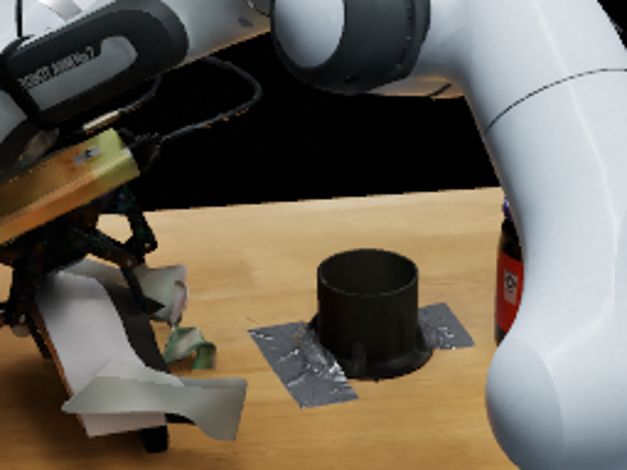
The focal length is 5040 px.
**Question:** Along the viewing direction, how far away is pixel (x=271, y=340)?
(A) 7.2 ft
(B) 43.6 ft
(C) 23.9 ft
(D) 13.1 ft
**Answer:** D

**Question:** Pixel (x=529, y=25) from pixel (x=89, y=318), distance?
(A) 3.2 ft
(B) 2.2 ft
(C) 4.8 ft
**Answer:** B

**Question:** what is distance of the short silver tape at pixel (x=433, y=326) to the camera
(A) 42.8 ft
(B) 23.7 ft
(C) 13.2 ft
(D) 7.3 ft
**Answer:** C

